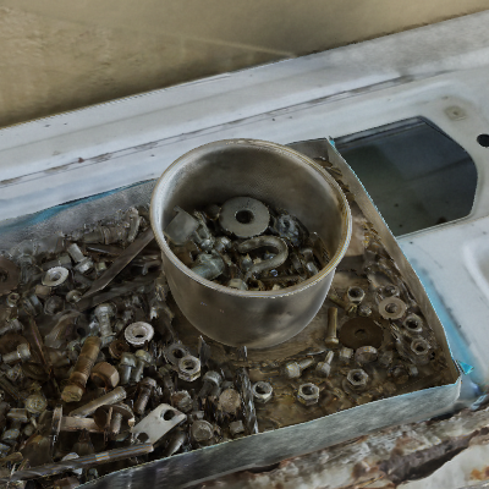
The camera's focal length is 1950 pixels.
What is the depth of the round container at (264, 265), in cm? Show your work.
Actual size: about 14.6 cm
Edge pixels: (226, 139), (287, 339)
Apparent size = sqrt((287 - 226)^2 + (339 - 139)^2) = 209 px
Distance from the camera = focal length * actual size / apparent size = 1950 * 14.6 / 209 = 136.2 cm
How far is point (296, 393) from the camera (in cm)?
135.9
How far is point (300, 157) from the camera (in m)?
1.362
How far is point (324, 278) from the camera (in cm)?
131.9
